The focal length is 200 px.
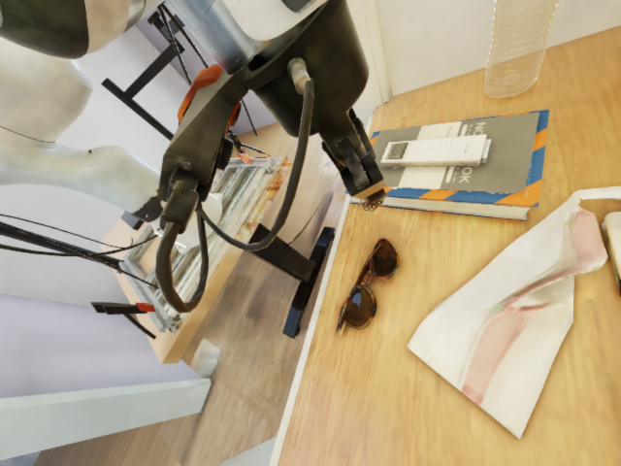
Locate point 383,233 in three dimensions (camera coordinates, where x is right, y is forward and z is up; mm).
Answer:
(118, 321, -1)

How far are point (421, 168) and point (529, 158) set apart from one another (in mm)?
113

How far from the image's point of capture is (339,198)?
1.404 metres

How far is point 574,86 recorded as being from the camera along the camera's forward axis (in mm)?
287

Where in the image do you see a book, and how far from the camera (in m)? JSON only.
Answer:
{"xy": [414, 197], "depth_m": 0.288}

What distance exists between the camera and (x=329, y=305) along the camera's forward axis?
0.308 metres

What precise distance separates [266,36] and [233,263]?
1.693 feet

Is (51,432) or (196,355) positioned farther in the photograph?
(196,355)

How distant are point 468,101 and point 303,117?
44.9cm

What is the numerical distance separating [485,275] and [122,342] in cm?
197.8

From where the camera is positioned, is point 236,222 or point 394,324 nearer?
point 394,324

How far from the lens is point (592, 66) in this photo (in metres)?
0.289

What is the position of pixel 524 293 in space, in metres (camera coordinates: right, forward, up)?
(0.202, 0.189, -0.057)

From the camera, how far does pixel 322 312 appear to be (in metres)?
0.308

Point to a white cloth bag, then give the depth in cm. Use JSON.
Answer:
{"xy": [519, 290], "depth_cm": 19.3}

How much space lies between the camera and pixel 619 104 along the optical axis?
0.252 meters

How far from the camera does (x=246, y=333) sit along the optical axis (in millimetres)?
1242

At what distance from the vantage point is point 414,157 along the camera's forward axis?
0.301m

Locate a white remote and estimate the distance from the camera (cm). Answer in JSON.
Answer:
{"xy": [471, 155], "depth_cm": 26.0}

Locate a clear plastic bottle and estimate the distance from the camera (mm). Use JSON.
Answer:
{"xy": [511, 49], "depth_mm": 279}

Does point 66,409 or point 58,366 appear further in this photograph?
point 58,366
